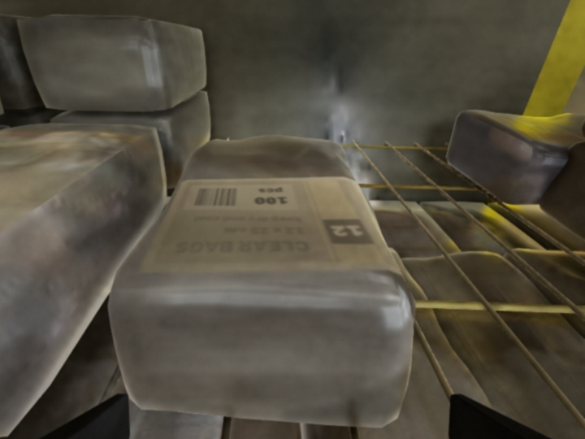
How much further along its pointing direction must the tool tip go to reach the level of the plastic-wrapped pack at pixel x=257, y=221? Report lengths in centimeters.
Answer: 4.2 centimeters
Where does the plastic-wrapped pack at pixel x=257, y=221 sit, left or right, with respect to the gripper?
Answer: left
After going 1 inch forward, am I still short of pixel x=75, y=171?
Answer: yep
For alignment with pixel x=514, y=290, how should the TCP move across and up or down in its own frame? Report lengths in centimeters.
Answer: 22.1 centimeters to the right, 4.6 centimeters down
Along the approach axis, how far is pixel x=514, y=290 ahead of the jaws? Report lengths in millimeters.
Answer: 184 millimeters
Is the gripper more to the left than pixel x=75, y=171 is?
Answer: nope
